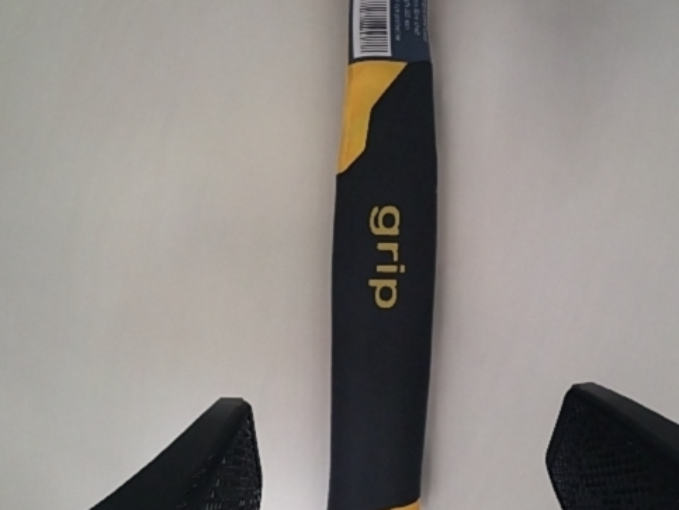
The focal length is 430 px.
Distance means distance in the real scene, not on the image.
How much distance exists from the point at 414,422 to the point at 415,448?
0.034ft

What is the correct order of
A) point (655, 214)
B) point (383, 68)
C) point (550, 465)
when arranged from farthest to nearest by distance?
1. point (655, 214)
2. point (383, 68)
3. point (550, 465)

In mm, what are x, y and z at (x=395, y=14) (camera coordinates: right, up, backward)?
(16, 69, -109)

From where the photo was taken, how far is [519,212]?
0.136 meters

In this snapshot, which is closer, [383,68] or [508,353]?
[383,68]

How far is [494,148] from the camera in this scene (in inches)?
5.27

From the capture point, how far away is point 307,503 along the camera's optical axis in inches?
5.79

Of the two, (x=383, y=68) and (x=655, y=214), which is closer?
(x=383, y=68)

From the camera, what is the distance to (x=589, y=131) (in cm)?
13.3

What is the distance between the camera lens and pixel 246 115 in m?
0.132

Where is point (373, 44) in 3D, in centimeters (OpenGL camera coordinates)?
(0.9, 5.9, -11.0)

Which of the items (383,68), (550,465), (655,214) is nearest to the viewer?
(550,465)

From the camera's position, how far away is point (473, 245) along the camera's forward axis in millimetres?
137

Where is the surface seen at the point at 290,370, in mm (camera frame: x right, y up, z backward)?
(-17, -39, -141)

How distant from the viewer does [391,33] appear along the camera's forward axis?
10.9cm

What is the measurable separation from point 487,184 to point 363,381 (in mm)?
75

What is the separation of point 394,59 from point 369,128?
0.021 metres

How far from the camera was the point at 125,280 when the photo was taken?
138 millimetres

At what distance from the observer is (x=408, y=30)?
0.359 feet

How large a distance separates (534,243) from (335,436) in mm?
92

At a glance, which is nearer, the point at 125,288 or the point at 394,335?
the point at 394,335

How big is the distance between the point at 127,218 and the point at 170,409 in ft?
0.232

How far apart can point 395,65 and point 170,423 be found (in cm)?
14.3
